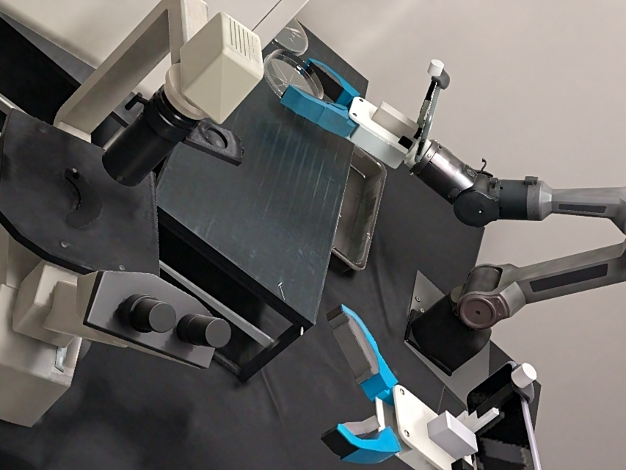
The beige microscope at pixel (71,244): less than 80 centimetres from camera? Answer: No
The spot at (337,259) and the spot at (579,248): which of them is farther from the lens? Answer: The spot at (579,248)
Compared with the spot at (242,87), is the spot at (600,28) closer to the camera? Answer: No
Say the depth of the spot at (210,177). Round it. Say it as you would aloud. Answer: One hundred fifty-five centimetres
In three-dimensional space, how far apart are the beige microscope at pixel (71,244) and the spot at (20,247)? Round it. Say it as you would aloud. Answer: Eight centimetres
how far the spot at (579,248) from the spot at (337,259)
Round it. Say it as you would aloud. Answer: Sixty-one centimetres
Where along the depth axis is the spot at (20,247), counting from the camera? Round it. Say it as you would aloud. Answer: One hundred thirty-two centimetres
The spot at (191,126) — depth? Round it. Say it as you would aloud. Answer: One hundred twenty-two centimetres
